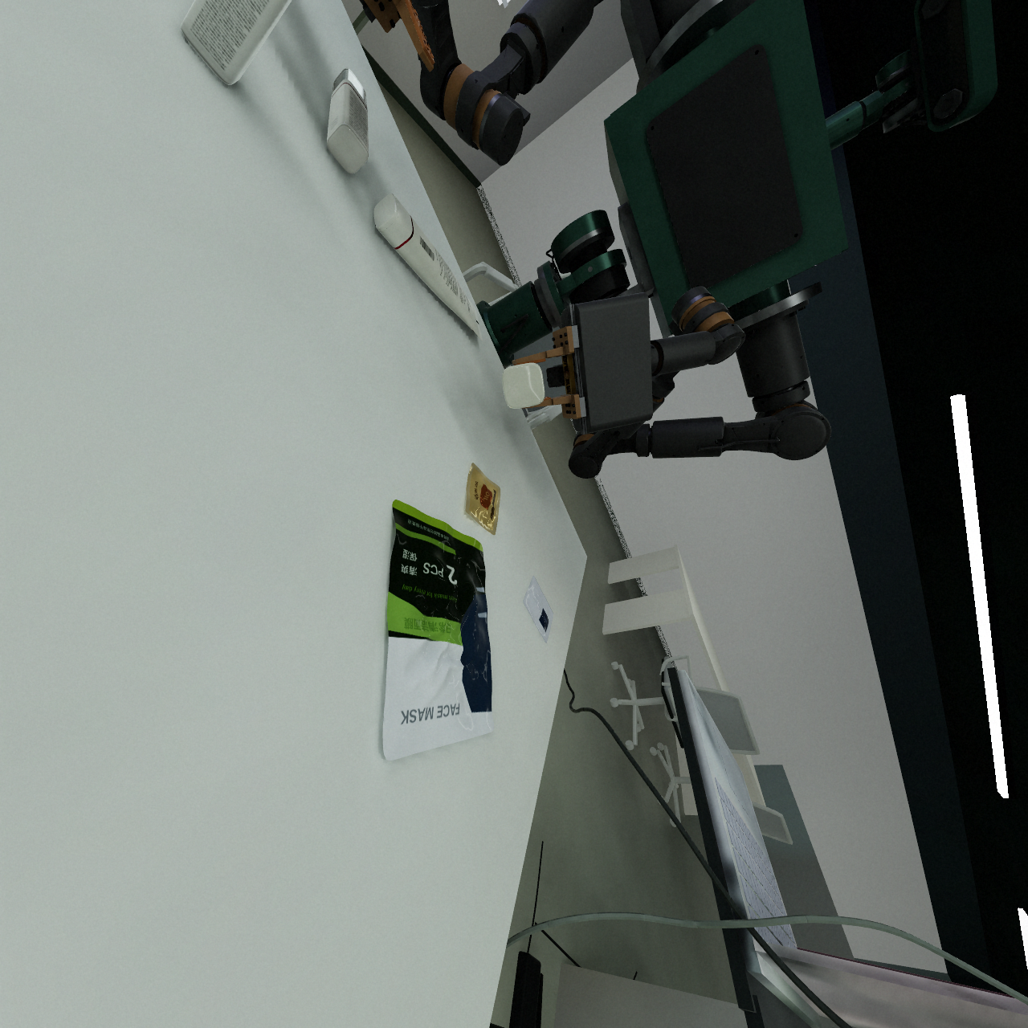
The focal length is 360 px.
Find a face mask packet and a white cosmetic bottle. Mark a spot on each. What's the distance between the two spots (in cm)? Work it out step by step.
Face mask packet: at (432, 626), depth ≈ 25.6 cm
White cosmetic bottle: at (345, 112), depth ≈ 32.8 cm
Gap in the image plane ≈ 45.8 cm
Depth gap = 32.8 - 25.6 = 7.2 cm
Straight-line distance = √(gap in the image plane² + depth gap²) = √(45.8² + 7.2²) = 46.4 cm
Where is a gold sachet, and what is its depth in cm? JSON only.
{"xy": [483, 498], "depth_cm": 38.3}
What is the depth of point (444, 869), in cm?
21.2
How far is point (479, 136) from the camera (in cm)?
52.0
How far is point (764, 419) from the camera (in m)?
0.625
